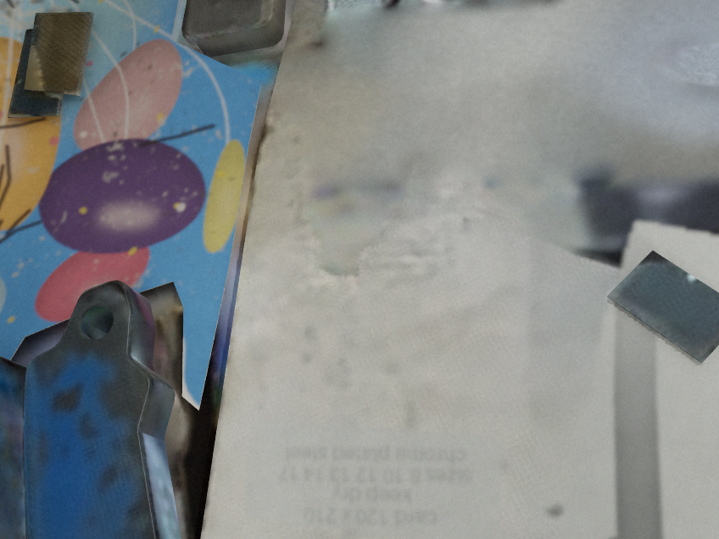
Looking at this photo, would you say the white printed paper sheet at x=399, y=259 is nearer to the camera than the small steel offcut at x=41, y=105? yes
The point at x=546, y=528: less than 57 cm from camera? yes
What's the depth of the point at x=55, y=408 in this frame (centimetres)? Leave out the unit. 30.5
